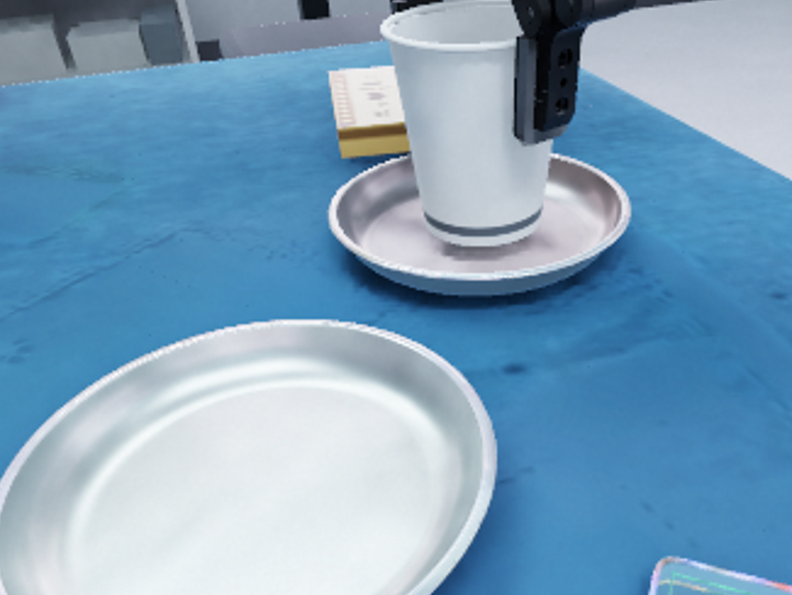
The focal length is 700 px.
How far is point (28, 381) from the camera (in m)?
0.257
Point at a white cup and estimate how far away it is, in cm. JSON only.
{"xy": [503, 179], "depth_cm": 28.2}
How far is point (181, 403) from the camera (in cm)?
23.8
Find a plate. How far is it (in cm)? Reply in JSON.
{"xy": [359, 469], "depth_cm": 21.4}
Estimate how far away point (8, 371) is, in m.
0.262
